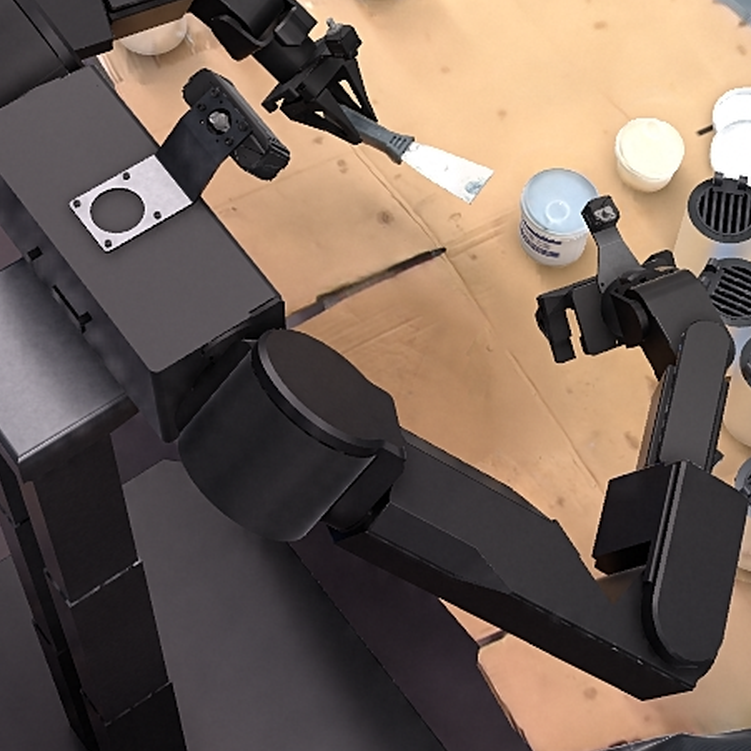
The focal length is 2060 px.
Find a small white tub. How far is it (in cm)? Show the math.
Position in the image: (656, 145)
Opposite edges: (650, 118), (650, 191)
Span in the image = 191 - 118 = 73 px
Physical span ≈ 8.2 cm
Depth = focal length * physical span / span in the image = 2060 * 8.2 / 73 = 231.4 cm
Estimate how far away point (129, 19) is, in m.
2.06
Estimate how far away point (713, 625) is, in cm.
165.6
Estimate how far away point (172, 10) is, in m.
2.10
